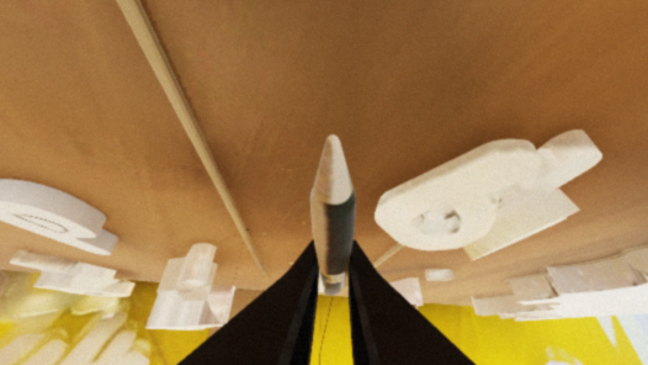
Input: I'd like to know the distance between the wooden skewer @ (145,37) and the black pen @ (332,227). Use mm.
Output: 57 millimeters
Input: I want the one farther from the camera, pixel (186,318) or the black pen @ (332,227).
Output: Pixel (186,318)
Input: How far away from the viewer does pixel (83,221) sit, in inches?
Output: 4.5 inches
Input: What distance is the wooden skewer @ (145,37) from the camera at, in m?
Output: 0.049 meters
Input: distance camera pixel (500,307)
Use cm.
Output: 29.2 centimeters
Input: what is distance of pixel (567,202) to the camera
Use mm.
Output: 74 millimeters
